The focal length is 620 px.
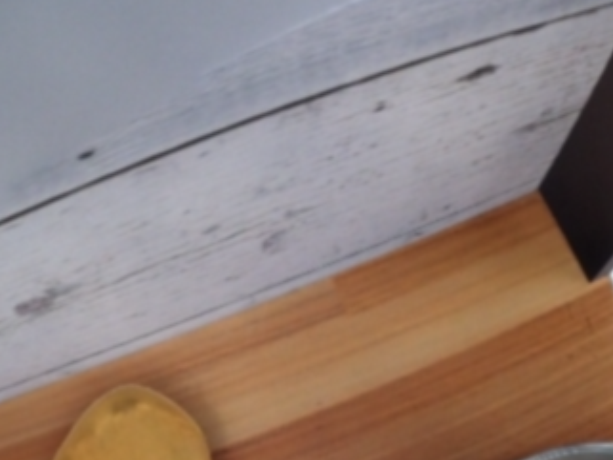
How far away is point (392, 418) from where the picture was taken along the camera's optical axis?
22.2 cm

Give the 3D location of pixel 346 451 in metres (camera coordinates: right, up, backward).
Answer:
(0.016, -0.081, -0.217)

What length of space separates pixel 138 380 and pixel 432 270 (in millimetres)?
125

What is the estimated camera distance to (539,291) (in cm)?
23.9

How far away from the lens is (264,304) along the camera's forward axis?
0.795 ft

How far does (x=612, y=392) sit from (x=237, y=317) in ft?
0.505

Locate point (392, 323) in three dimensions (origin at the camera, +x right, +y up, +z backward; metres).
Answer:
(0.034, -0.036, -0.237)

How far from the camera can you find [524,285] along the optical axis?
24.1 cm

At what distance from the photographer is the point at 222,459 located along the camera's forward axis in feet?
0.715

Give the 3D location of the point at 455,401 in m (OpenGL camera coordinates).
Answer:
(0.057, -0.064, -0.223)

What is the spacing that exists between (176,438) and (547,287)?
156 millimetres

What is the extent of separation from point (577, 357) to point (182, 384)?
15.7 cm

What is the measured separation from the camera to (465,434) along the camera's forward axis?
0.714ft

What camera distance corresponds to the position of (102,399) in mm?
205

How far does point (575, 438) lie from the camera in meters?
0.214

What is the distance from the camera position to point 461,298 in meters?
0.240

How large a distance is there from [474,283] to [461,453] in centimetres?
6.8

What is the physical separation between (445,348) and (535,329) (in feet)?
0.125
